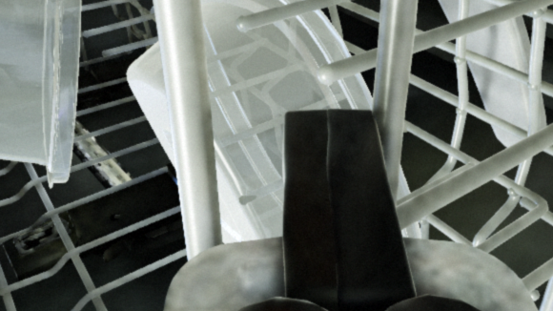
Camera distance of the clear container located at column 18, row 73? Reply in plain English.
33.3 centimeters, roughly.
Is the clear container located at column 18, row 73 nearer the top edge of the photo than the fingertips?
Yes.
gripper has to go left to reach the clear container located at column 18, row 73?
yes
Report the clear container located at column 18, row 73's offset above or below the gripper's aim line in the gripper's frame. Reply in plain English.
Go 9.0 centimeters down.
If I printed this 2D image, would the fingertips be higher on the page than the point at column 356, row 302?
Yes.
